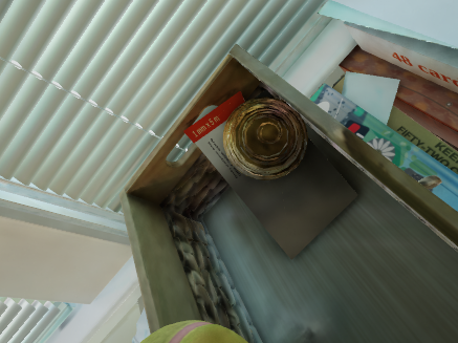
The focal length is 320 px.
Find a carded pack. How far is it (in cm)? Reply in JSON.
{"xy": [288, 177], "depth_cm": 28.5}
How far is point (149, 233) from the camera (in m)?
0.299
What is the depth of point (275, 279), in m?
0.295
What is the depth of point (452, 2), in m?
0.235
